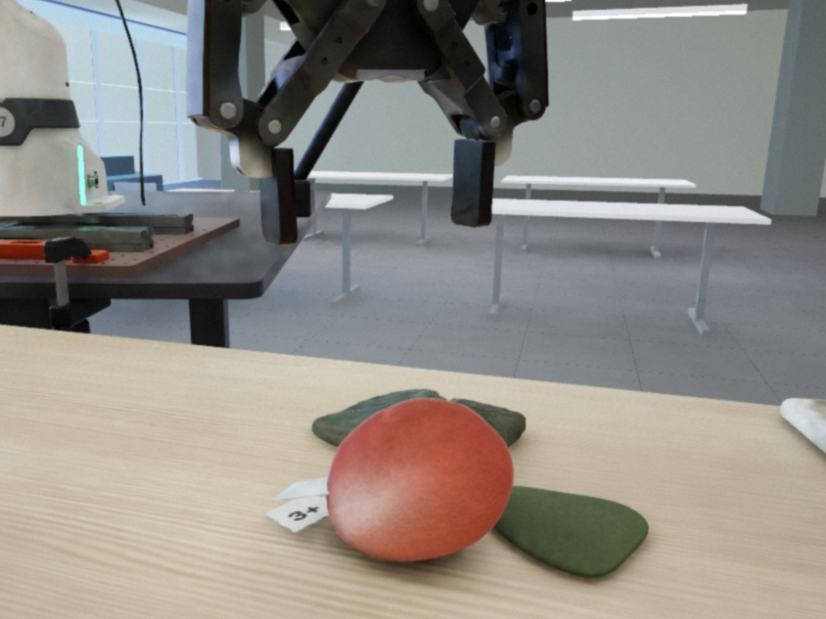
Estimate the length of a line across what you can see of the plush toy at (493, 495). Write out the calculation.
Real size ≈ 14.5 cm
Opposite edges: (333, 455), (647, 534)
Size in pixels = sqrt((647 - 333)^2 + (534 - 455)^2) = 324 px
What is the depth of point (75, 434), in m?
0.444
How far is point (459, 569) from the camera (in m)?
0.308
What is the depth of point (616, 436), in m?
0.441
